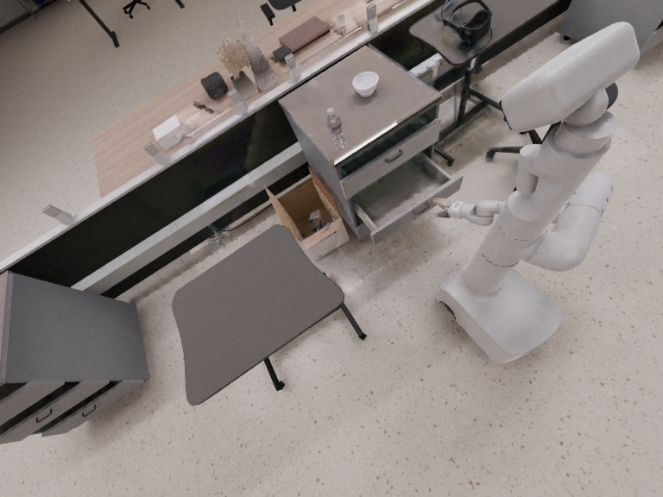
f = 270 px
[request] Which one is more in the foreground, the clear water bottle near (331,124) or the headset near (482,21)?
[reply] the clear water bottle
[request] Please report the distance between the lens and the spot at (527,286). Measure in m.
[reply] approximately 1.37m
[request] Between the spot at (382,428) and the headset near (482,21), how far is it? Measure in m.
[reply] approximately 2.29m
